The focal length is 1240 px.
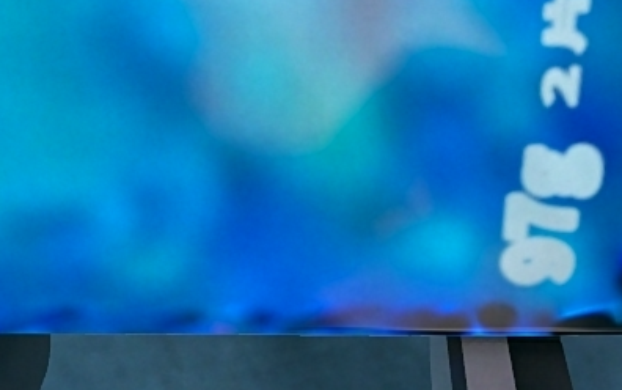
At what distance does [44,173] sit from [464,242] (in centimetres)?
4.3

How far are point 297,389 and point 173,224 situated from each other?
19.1cm

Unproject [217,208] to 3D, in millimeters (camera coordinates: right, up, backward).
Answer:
(-10, -1, -127)

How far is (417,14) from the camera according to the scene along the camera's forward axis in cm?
11.8

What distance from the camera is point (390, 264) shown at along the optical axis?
12.9 centimetres

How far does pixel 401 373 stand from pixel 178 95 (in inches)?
7.85

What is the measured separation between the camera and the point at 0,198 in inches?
5.02

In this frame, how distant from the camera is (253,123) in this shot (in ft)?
0.404

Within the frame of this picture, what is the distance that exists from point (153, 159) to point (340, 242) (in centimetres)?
2.1

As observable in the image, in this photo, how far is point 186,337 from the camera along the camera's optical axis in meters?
0.309

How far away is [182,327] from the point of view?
0.134 meters

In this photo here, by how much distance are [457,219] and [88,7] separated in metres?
0.042

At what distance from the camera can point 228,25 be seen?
119mm

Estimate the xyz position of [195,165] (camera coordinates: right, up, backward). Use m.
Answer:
(-0.012, 0.003, -0.125)

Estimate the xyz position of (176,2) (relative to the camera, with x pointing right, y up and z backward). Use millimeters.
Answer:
(-13, 18, -118)

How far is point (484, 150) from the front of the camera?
0.405ft

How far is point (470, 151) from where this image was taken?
0.123 m

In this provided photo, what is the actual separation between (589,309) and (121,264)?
0.050m
